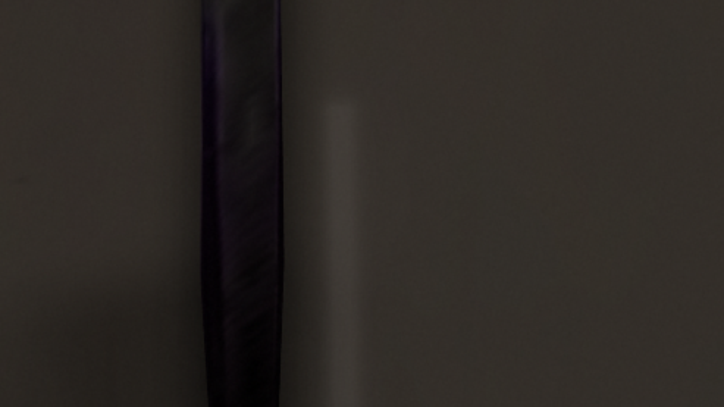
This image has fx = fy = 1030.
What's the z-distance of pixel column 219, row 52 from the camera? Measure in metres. 0.181
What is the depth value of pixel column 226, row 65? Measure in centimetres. 18.1
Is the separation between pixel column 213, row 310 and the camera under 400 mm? Yes.
